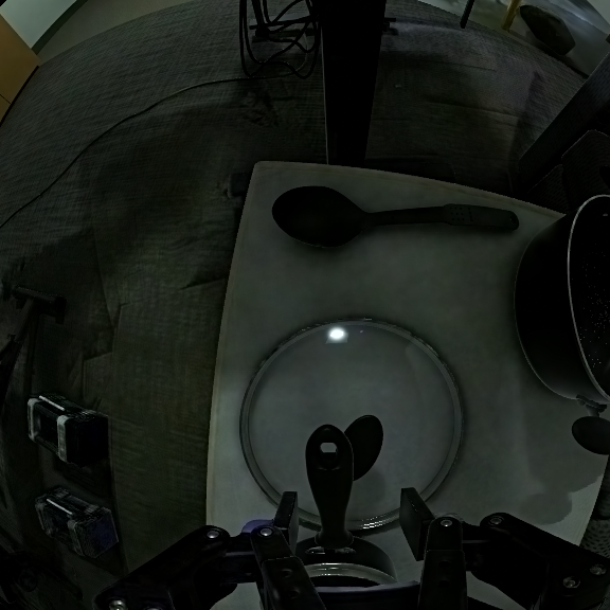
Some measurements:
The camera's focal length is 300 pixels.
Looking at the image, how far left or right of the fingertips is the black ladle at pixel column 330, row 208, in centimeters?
0.6 left
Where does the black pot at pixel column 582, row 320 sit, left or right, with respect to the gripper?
right
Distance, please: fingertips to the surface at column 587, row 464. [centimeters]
40.1
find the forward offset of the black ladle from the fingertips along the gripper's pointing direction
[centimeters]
15.9
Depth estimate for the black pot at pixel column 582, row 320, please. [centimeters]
30.1
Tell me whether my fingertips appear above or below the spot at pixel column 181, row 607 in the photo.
above
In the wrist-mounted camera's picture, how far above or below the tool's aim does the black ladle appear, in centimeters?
23.0 up
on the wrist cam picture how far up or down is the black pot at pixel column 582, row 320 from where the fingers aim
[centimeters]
10.3 up
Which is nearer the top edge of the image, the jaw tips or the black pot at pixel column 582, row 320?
the black pot at pixel column 582, row 320
